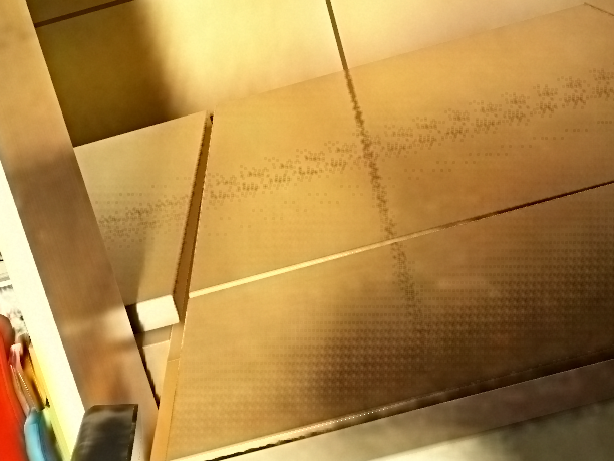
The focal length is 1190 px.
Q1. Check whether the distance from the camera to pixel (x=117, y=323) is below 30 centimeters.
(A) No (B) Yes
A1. A

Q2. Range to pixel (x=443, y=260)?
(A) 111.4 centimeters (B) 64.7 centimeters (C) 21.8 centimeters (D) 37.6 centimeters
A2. B

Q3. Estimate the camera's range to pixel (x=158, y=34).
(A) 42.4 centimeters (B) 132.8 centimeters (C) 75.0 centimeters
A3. B

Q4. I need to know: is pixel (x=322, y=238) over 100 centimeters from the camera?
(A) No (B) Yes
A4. A

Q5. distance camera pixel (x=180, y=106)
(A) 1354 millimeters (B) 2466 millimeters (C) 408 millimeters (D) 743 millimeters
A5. A

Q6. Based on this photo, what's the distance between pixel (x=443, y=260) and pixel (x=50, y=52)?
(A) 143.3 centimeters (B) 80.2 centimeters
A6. B

